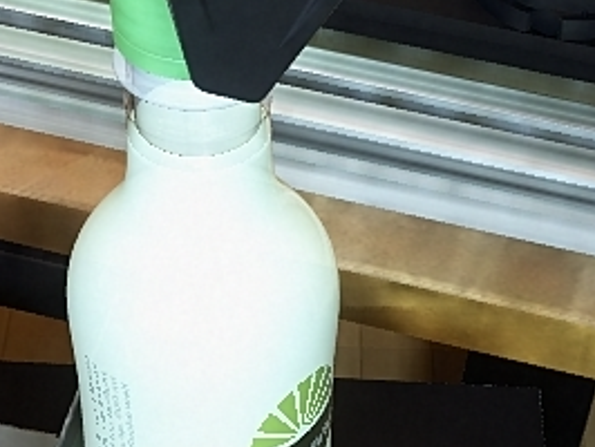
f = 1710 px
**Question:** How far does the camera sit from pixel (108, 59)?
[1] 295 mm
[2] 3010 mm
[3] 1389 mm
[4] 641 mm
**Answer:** 4

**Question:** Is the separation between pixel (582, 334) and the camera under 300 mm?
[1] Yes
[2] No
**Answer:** 2

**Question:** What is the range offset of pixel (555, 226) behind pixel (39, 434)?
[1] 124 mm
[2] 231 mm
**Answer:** 2

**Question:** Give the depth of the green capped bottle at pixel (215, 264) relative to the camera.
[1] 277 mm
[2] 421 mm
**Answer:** 1

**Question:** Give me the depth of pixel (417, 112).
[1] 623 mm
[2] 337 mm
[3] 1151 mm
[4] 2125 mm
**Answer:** 1

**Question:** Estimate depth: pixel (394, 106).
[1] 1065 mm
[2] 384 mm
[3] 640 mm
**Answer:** 3

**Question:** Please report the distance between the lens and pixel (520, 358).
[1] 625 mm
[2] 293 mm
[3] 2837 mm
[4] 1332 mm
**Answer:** 1

